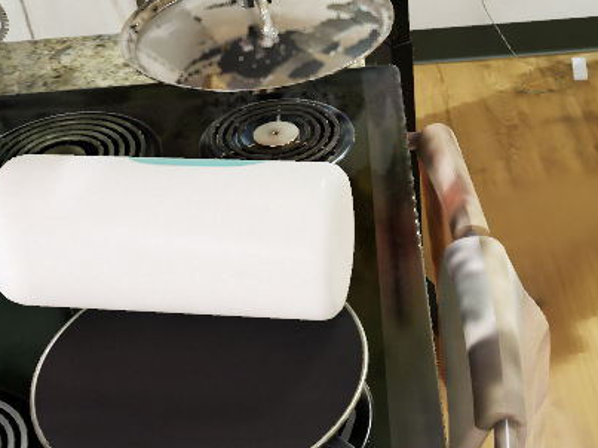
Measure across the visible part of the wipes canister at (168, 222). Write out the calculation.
Physical size ≈ 11.9 cm
Opposite edges: (166, 311), (170, 158)
Size in pixels = sqrt((170 - 166)^2 + (311 - 158)^2) = 153 px
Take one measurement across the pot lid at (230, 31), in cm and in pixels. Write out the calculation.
Physical size ≈ 31.5 cm
Opposite edges: (118, 37), (393, 23)
Size in pixels = sqrt((393 - 118)^2 + (37 - 23)^2) = 275 px
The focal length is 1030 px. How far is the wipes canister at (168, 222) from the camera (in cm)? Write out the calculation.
Depth = focal length * physical size / size in pixels = 1030 * 11.9 / 153 = 80.1 cm
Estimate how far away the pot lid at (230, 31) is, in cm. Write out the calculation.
Depth = focal length * physical size / size in pixels = 1030 * 31.5 / 275 = 118.0 cm
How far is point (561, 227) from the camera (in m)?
2.512
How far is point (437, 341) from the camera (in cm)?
223.7
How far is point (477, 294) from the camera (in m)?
1.014
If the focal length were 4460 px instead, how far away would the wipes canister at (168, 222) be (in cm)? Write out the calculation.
Depth = focal length * physical size / size in pixels = 4460 * 11.9 / 153 = 346.9 cm
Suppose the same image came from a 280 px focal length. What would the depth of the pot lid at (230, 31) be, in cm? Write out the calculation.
Depth = focal length * physical size / size in pixels = 280 * 31.5 / 275 = 32.1 cm
